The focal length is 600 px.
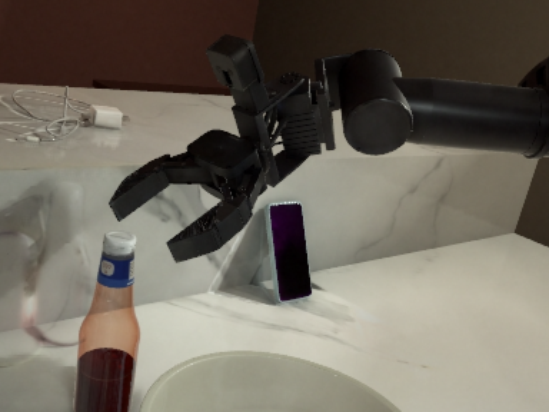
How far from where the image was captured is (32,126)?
848 mm

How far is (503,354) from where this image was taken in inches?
36.61

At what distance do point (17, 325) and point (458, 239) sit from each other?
992mm

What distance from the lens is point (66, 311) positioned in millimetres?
779

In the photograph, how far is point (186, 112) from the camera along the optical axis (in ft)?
3.784

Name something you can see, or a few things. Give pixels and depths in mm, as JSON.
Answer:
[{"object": "white charger", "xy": [106, 115], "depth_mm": 910}, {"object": "black phone", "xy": [285, 265], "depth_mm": 945}, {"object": "red ketchup bottle", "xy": [107, 351], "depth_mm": 577}]

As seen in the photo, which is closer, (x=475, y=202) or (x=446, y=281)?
(x=446, y=281)

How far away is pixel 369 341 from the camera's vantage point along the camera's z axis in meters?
0.887

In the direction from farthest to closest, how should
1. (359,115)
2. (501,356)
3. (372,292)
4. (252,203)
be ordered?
(372,292) → (501,356) → (359,115) → (252,203)

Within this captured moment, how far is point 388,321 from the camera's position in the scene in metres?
0.960

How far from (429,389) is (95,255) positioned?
1.558 feet

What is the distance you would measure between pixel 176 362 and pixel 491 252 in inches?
35.19

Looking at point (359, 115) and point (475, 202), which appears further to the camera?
point (475, 202)

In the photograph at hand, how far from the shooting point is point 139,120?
1009 millimetres

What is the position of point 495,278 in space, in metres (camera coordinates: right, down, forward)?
(0.448, 0.147, 1.232)

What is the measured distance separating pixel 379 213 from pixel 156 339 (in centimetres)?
54.2

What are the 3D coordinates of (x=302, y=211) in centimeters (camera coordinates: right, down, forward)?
(4.6, 0.8, 98.1)

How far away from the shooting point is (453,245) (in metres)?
1.382
